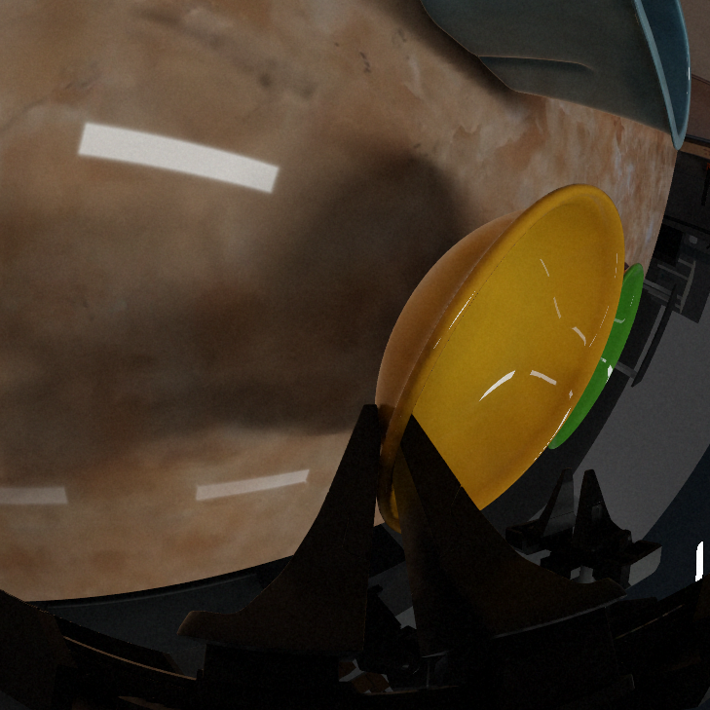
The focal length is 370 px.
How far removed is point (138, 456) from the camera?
0.136 m

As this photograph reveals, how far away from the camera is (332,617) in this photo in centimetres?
4.7

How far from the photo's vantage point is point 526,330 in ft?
0.576

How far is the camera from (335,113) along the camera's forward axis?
11.7cm

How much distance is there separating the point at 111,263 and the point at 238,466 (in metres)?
0.114

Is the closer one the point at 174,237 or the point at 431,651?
the point at 431,651

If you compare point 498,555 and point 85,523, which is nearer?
point 498,555

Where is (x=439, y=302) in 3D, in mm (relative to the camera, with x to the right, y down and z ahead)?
(21, -13, 90)

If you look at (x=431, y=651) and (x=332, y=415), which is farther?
(x=332, y=415)

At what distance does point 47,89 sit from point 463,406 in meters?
0.209

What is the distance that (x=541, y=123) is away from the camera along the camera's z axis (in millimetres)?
187

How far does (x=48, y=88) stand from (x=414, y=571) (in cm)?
16.8

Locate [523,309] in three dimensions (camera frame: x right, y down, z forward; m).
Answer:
(0.082, -0.022, 0.168)

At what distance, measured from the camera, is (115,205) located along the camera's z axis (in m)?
0.091

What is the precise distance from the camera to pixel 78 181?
0.080 m

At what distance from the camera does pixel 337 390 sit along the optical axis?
18.9 centimetres

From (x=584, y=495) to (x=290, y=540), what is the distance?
26.6cm

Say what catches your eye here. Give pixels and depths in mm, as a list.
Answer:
- blue cutlery cup (594, 34): 72 mm
